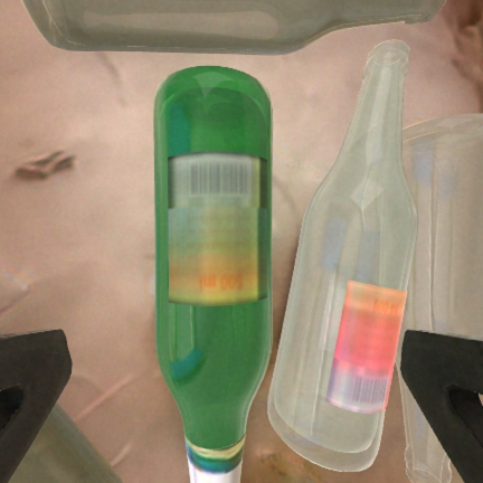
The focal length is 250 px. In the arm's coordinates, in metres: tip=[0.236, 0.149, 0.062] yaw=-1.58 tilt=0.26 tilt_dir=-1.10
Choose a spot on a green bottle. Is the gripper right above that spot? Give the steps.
Green bottle: pixel (192, 119)
Where the gripper would land: (209, 301)
Error right in the picture: about -0.007 m
Error up in the picture: about 0.087 m
Picture right, in the arm's axes = (cos(yaw), sin(yaw)) = (cos(-1.58), sin(-1.58)) = (-0.009, -1.000)
Picture up, in the arm's axes = (-sin(yaw), cos(yaw)) = (1.000, -0.009)
Move = error right * picture right + error up * picture up = -0.007 * (-0.009, -1.000) + 0.087 * (1.000, -0.009) = (0.087, 0.006) m
Target = tip + move = (0.236, 0.149) + (0.087, 0.006) = (0.323, 0.155) m
Length of the move = sqrt(0.087^2 + 0.006^2) = 0.087 m
Lined up (within 0.02 m)? 0.087 >= 0.02, so no
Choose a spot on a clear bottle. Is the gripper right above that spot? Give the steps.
Clear bottle: pixel (373, 251)
Where the gripper would land: (209, 301)
Error right in the picture: about 0.094 m
Error up in the picture: about 0.023 m
Picture right, in the arm's axes = (cos(yaw), sin(yaw)) = (cos(-1.58), sin(-1.58)) = (-0.009, -1.000)
Picture up, in the arm's axes = (-sin(yaw), cos(yaw)) = (1.000, -0.009)
Move = error right * picture right + error up * picture up = 0.094 * (-0.009, -1.000) + 0.023 * (1.000, -0.009) = (0.022, -0.094) m
Target = tip + move = (0.236, 0.149) + (0.022, -0.094) = (0.258, 0.055) m
Length of the move = sqrt(0.022^2 + (-0.094)^2) = 0.097 m
Lined up (within 0.02 m)? 0.097 >= 0.02, so no
